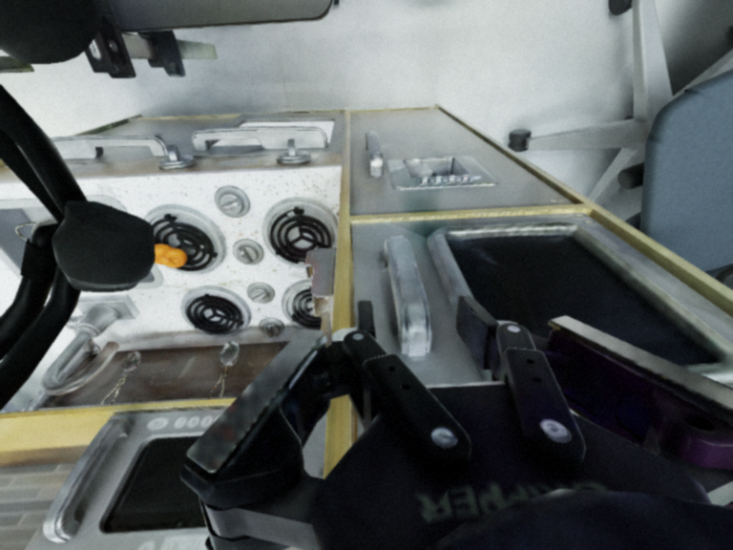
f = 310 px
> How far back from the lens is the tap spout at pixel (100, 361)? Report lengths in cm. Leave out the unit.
47.6
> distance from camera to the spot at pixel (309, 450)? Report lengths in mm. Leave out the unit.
359
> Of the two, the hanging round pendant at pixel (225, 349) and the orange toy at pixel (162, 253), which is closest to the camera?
orange toy
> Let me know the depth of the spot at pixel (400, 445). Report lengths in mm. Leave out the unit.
74
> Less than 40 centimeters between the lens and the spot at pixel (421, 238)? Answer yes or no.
Yes
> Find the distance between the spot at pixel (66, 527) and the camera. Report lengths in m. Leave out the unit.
0.295
